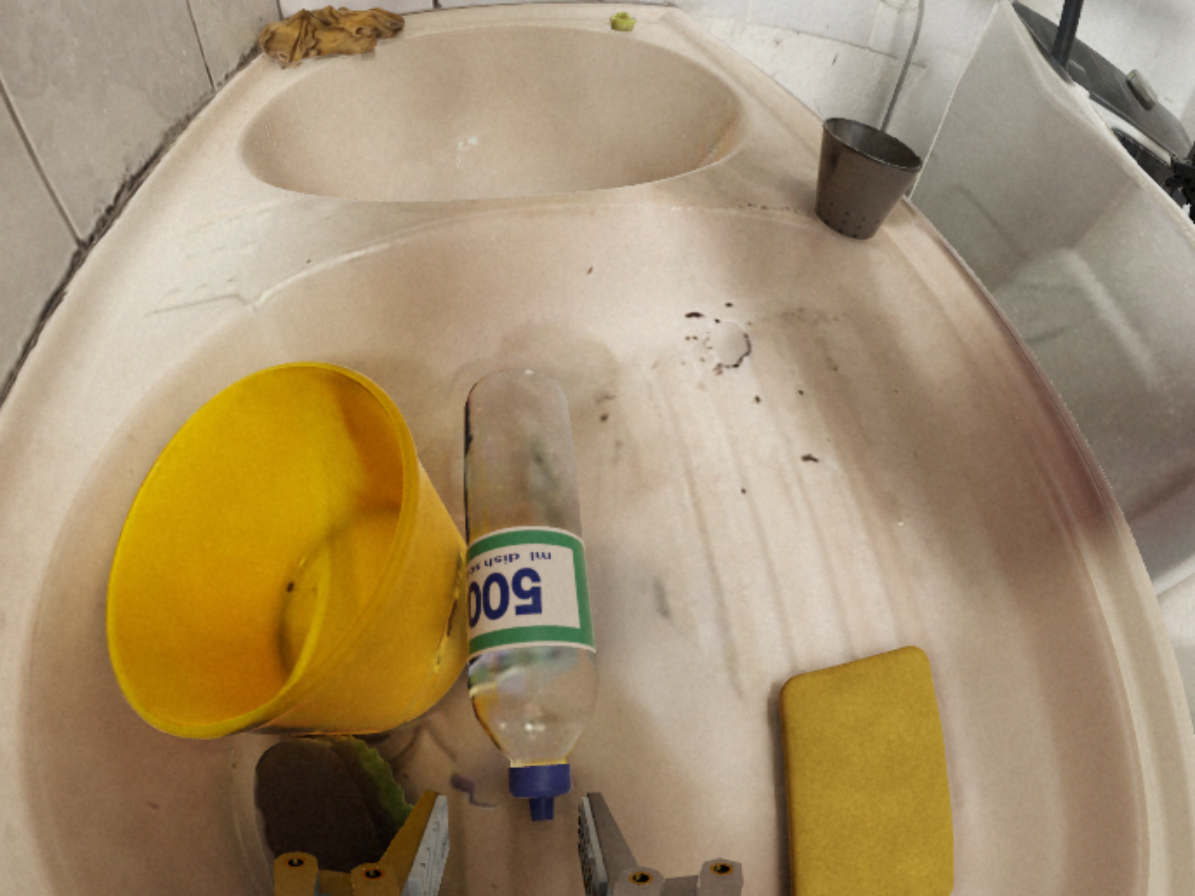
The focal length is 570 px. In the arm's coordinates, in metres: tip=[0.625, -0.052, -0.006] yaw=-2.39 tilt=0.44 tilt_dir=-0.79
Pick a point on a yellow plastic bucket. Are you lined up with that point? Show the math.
Yellow plastic bucket: at (282, 514)
Where the gripper would land: (518, 816)
Gap right in the picture ≈ -0.133 m
Gap up in the picture ≈ 0.150 m
Picture right, in the arm's axes = (cos(yaw), sin(yaw)) = (cos(-2.39), sin(-2.39)) = (-0.731, -0.683)
Picture up, in the arm's axes = (-sin(yaw), cos(yaw)) = (0.683, -0.731)
Move = gap right · picture right + gap up · picture up = -0.133 · (-0.731, -0.683) + 0.150 · (0.683, -0.731) = (0.200, -0.019) m
Goal = tip + move = (0.625, -0.052) + (0.200, -0.019) = (0.825, -0.071) m
Length of the move = √(0.200² + (-0.019)²) = 0.201 m
Lined up (within 0.02 m)? 0.201 ≥ 0.02, so no
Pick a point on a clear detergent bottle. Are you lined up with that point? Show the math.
Clear detergent bottle: at (534, 652)
Where the gripper would land: (518, 816)
Gap right in the picture ≈ 0.007 m
Gap up in the picture ≈ 0.065 m
Picture right, in the arm's axes = (cos(yaw), sin(yaw)) = (cos(-2.39), sin(-2.39)) = (-0.731, -0.683)
Picture up, in the arm's axes = (-sin(yaw), cos(yaw)) = (0.683, -0.731)
Move = gap right · picture right + gap up · picture up = 0.007 · (-0.731, -0.683) + 0.065 · (0.683, -0.731) = (0.039, -0.052) m
Goal = tip + move = (0.625, -0.052) + (0.039, -0.052) = (0.664, -0.104) m
Length of the move = √(0.039² + (-0.052)²) = 0.065 m
Lined up (within 0.02 m)? 0.065 ≥ 0.02, so no
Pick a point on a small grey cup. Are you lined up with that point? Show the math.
Small grey cup: at (845, 184)
Where the gripper would land: (518, 816)
Gap right in the picture ≈ 0.183 m
Gap up in the picture ≈ 0.288 m
Picture right, in the arm's axes = (cos(yaw), sin(yaw)) = (cos(-2.39), sin(-2.39)) = (-0.731, -0.683)
Picture up, in the arm's axes = (-sin(yaw), cos(yaw)) = (0.683, -0.731)
Move = gap right · picture right + gap up · picture up = 0.183 · (-0.731, -0.683) + 0.288 · (0.683, -0.731) = (0.063, -0.336) m
Goal = tip + move = (0.625, -0.052) + (0.063, -0.336) = (0.688, -0.388) m
Length of the move = √(0.063² + (-0.336)²) = 0.342 m
Lined up (within 0.02 m)? 0.342 ≥ 0.02, so no
